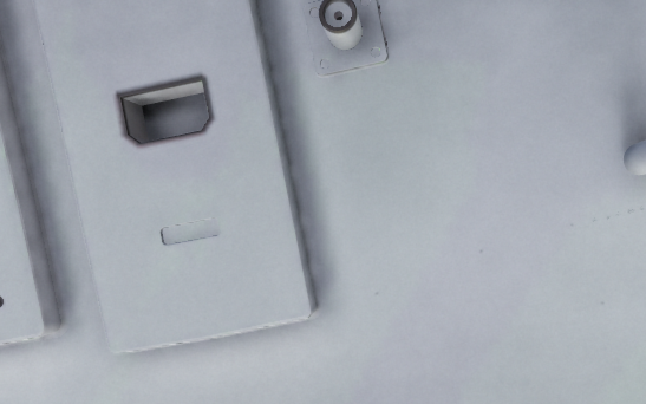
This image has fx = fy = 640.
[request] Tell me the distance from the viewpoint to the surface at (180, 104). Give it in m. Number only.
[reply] 0.170
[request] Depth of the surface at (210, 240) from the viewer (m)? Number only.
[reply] 0.156
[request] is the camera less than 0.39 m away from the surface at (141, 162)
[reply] yes
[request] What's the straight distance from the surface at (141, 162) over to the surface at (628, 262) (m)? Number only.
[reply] 0.119
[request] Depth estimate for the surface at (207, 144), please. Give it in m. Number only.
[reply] 0.157
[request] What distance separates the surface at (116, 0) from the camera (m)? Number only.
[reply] 0.161
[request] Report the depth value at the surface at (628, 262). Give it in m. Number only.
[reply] 0.149
